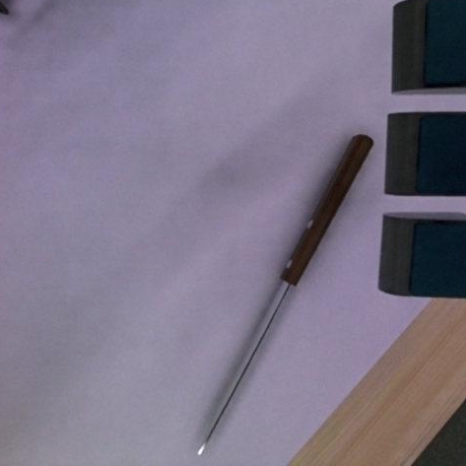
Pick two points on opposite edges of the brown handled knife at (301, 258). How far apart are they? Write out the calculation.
True span ≈ 20.7 cm
Endpoints: (200, 454), (365, 135)
Apparent span = √((365 − 200)² + (454 − 135)²) = 359 px
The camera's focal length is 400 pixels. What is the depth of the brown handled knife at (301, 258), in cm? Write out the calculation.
Depth = focal length × true span / apparent span = 400 × 20.7 / 359 = 23.1 cm
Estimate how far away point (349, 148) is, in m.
0.247
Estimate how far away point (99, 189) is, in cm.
22.0
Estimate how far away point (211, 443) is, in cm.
23.8
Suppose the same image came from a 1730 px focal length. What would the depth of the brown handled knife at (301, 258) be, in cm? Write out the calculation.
Depth = focal length × true span / apparent span = 1730 × 20.7 / 359 = 99.8 cm
